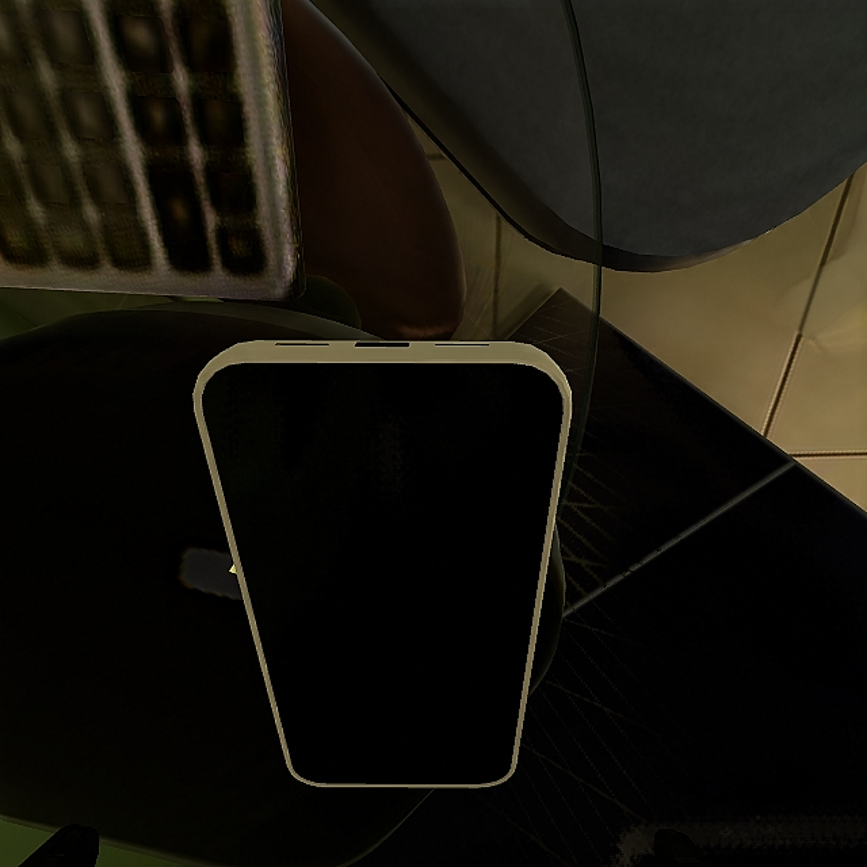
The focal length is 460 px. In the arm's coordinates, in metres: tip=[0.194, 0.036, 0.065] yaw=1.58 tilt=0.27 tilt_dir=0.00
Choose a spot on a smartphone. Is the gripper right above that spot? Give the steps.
Smartphone: pixel (419, 535)
Going straight down, the gripper lands at: (400, 581)
Offset right in the picture ≈ 0.005 m
Offset up in the picture ≈ 0.016 m
Picture right, in the arm's axes = (cos(yaw), sin(yaw)) = (cos(1.58), sin(1.58)) = (-0.009, 1.000)
Picture up, in the arm's axes = (-sin(yaw), cos(yaw)) = (-1.000, -0.009)
Move = offset right × picture right + offset up × picture up = 0.005 × (-0.009, 1.000) + 0.016 × (-1.000, -0.009) = (-0.016, 0.005) m
Target = tip + move = (0.194, 0.036) + (-0.016, 0.005) = (0.178, 0.041) m
Distance to move = √((-0.016)² + 0.005²) = 0.017 m
Lined up (within 0.02 m)? 0.017 < 0.02, so yes
